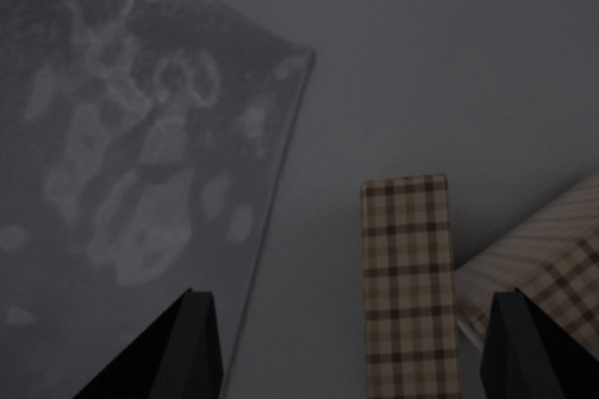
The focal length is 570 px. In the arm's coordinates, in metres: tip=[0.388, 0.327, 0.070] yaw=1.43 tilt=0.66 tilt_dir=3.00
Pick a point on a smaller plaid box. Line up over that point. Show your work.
Smaller plaid box: pixel (413, 371)
Where the gripper would land: (344, 281)
Offset right in the image ≈ 0.021 m
Offset up in the image ≈ -0.022 m
Image right, in the arm's axes = (cos(yaw), sin(yaw)) = (cos(1.43), sin(1.43)) = (0.140, 0.990)
Image up, in the arm's axes = (-sin(yaw), cos(yaw)) = (-0.990, 0.140)
Move = offset right * image right + offset up * image up = 0.021 * (0.140, 0.990) + (-0.022) * (-0.990, 0.140) = (0.025, 0.018) m
Target = tip + move = (0.388, 0.327) + (0.025, 0.018) = (0.413, 0.345) m
Length of the move = sqrt(0.025^2 + 0.018^2) = 0.031 m
Already lined up (within 0.02 m)? 0.031 >= 0.02, so no
